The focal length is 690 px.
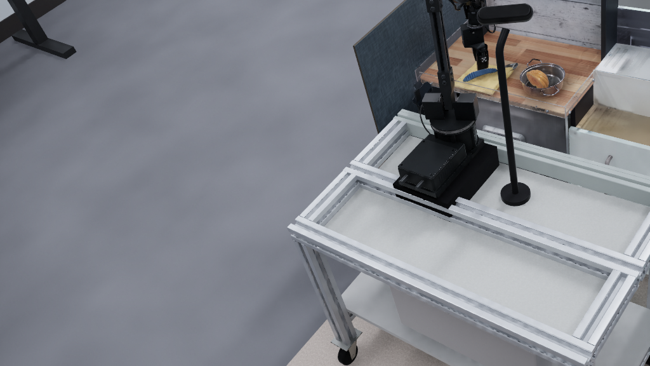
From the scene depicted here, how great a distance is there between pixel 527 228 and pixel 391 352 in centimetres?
62.1

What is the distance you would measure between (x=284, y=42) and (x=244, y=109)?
18.96 inches

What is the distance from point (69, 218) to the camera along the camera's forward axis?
2.572 meters

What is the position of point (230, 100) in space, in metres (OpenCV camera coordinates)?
(-0.391, -0.344, 2.879)

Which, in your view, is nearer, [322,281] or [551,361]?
[551,361]

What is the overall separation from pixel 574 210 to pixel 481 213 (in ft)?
0.593

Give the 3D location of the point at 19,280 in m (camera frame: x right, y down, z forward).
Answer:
(-1.054, 0.336, 2.390)

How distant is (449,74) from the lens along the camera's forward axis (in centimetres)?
136.8

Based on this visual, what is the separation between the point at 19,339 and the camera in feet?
7.152

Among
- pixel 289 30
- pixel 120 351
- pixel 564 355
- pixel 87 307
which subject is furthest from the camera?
pixel 289 30

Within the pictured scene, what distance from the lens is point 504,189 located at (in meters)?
1.441

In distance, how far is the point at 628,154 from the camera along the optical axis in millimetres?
1512

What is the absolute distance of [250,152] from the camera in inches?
101.53

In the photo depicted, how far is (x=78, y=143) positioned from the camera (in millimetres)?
2947

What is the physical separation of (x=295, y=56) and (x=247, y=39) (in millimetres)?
346

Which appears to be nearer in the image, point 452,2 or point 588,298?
point 588,298

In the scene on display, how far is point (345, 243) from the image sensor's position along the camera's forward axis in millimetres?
1412

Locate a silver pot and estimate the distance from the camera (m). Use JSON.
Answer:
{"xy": [557, 75], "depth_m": 1.594}
